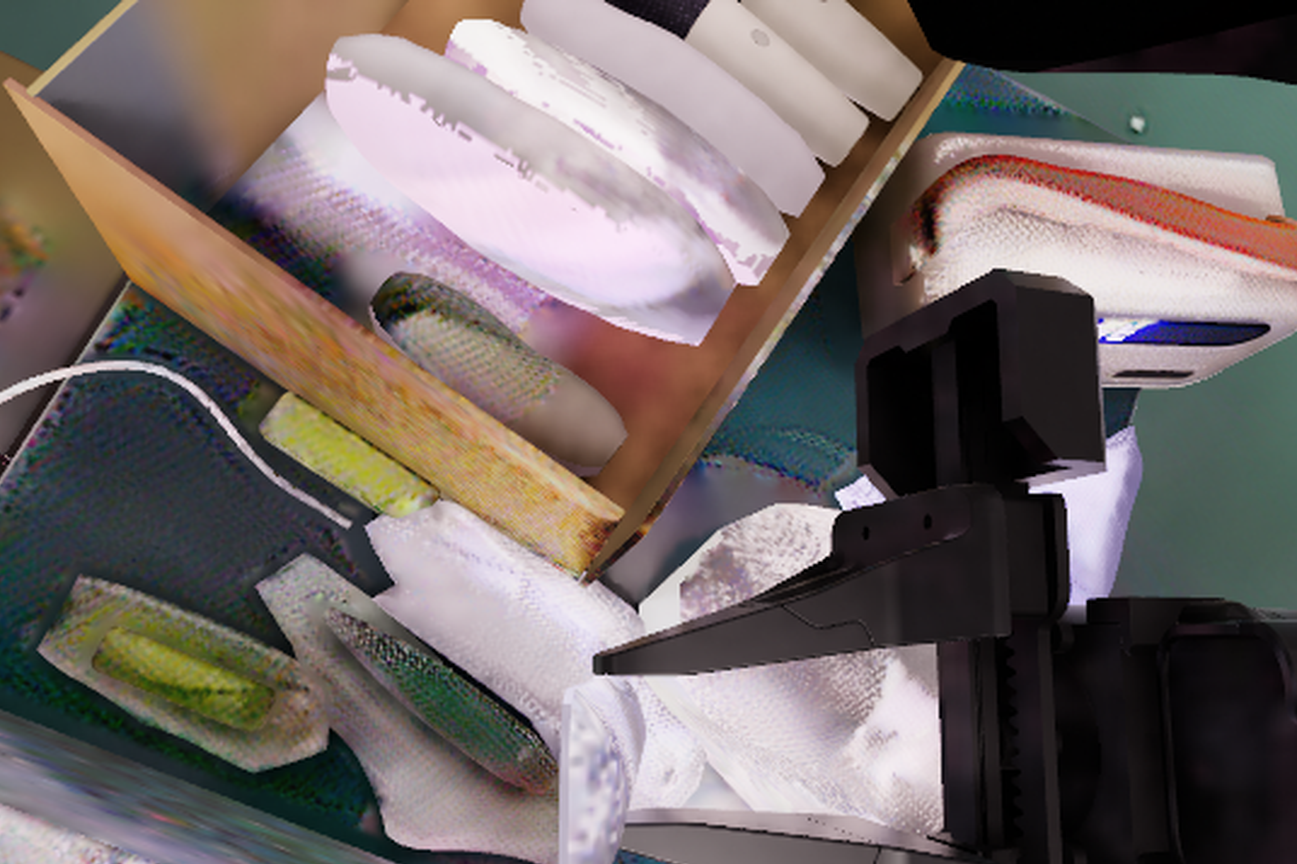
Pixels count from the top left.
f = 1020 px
The real-world length of the white elongated oval slab seen at <652, 267> comes to approximately 0.150 meters.
